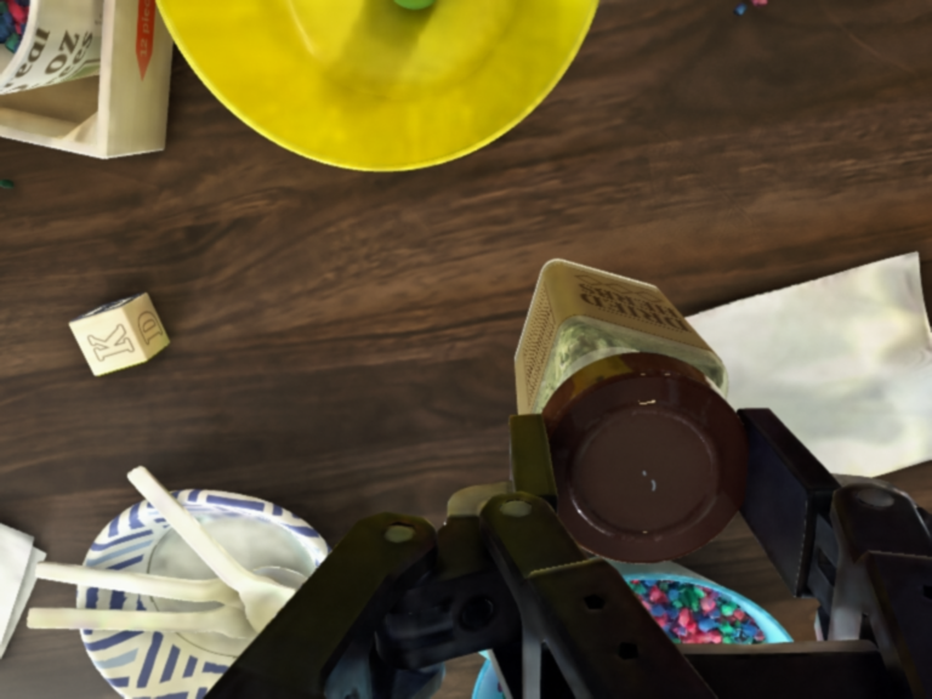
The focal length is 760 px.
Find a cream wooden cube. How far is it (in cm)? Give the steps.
Position in the image: (141, 336)
Edges: (83, 353), (157, 316)
Apparent size = sqrt((157 - 83)^2 + (353 - 316)^2) = 83 px
True size ≈ 4.0 cm
Depth = focal length * true size / apparent size = 760 * 4.0 / 83 = 36.6 cm
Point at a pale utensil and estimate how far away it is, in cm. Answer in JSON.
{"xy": [262, 590], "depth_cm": 42.4}
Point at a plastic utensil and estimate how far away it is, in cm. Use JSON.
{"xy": [86, 619], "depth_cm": 40.5}
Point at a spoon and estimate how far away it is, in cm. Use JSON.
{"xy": [188, 589], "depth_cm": 41.1}
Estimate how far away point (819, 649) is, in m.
0.092
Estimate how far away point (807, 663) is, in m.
0.090
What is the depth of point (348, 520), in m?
0.432
